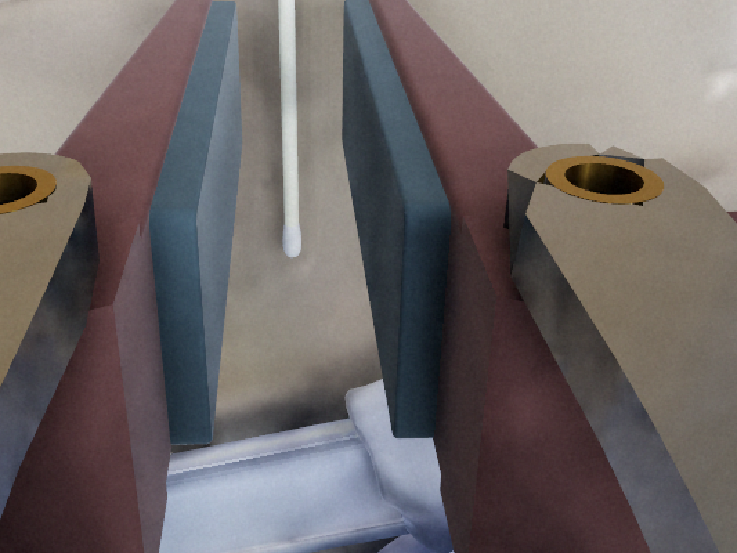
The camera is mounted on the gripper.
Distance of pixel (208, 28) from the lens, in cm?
Depth: 9.3 centimeters.
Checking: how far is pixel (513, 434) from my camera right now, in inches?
Close to 1.9 inches.
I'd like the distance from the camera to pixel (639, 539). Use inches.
Roughly 2.1 inches from the viewpoint.
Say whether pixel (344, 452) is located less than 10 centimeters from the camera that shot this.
no
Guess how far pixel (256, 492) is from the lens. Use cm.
Roughly 13.4 centimeters.
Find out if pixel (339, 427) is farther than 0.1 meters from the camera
yes
